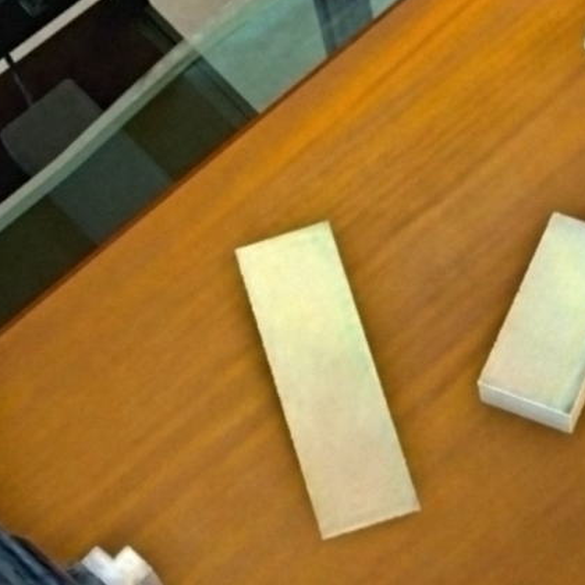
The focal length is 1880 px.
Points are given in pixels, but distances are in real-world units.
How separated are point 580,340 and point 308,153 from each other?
11.4 centimetres

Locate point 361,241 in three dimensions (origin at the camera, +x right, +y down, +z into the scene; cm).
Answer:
(2.2, -1.6, 59.2)

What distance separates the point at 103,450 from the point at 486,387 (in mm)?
119

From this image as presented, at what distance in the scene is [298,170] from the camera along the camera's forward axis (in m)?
0.607

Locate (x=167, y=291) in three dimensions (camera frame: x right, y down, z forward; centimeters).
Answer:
(-3.9, 0.0, 59.5)

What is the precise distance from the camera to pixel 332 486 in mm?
554

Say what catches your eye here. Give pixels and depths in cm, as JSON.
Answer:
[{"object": "wooden rectangular block", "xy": [580, 282], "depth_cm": 55.9}, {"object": "wooden wedge", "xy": [333, 404], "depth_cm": 56.0}]

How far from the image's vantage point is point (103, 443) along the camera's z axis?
0.576 m

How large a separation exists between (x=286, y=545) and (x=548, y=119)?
162 millimetres

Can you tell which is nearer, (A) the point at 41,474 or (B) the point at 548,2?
(A) the point at 41,474

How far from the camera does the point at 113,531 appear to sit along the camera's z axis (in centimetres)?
56.3

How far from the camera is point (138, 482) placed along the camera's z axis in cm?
56.9

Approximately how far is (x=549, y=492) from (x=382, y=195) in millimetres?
112

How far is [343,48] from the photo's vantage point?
2.051 ft

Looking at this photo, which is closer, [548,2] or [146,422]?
[146,422]

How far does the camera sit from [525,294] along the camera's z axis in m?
0.560

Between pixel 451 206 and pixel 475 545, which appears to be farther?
pixel 451 206

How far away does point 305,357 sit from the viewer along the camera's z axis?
0.565 meters
